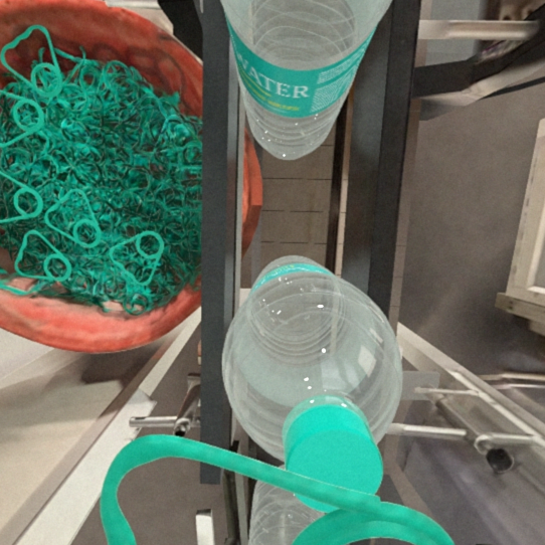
How far is the spot at pixel (536,256) to the green carry ring near (22,190)? Use a full sentence.

The direct distance between the spot at pixel (536,256) and the green carry ring near (22,190) works out to 1.457 m.

What is the depth value of the green carry ring near (22,190)? Use a full sentence.

The z-distance from the camera to the green carry ring near (22,190) is 0.387 m.

Which is farther from the spot the photo was taken from, the spot at pixel (536,256) or the spot at pixel (82,124)? Use a full sentence.

In terms of distance to the camera, between the spot at pixel (536,256) and the spot at pixel (82,124) the larger belongs to the spot at pixel (536,256).

Checking: how far is the spot at pixel (68,214) from my camera right now? Use a full sentence.

Looking through the camera, the spot at pixel (68,214) is about 0.422 m away.

How far is the spot at pixel (232,177) to the spot at pixel (228,181)? Reply in plain English.

Straight-line distance, the spot at pixel (232,177) to the spot at pixel (228,181): 0.022 m.

